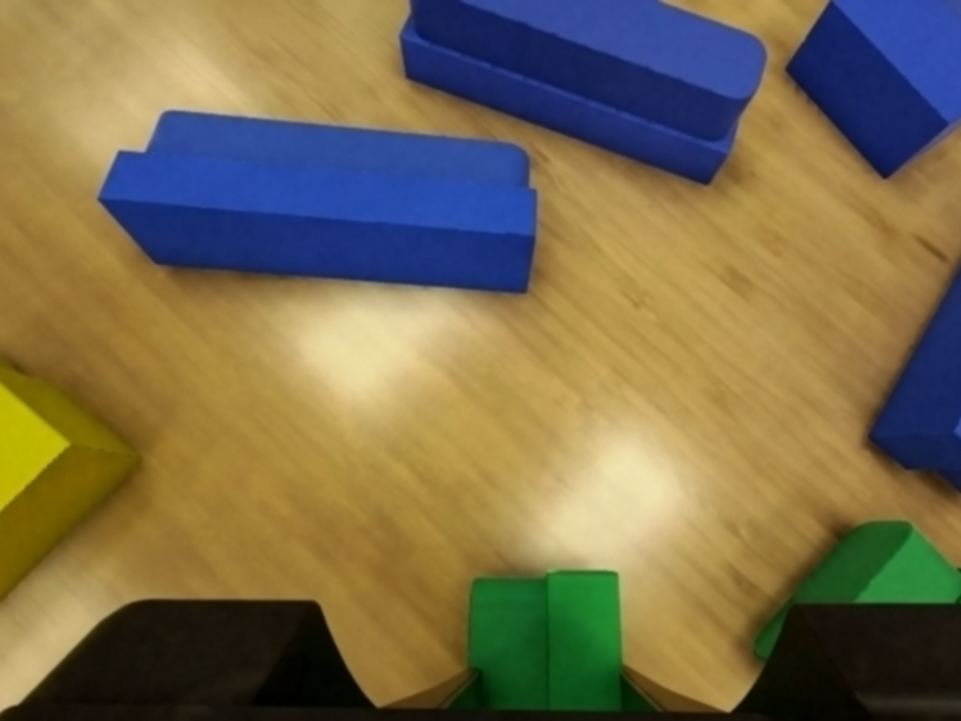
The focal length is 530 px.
* **left/right shift for the long blue block at pixel <379, 222> (m):** left 0.051
* **gripper lateral delta to the small blue block at pixel <957, 53> (m):** right 0.148
* **wrist cam up-down from the gripper's centerline to the long blue block at pixel <379, 222> (m):** up 0.115
* **the small blue block at pixel <957, 53> forward distance from tips along the gripper's axis (m):** 0.129
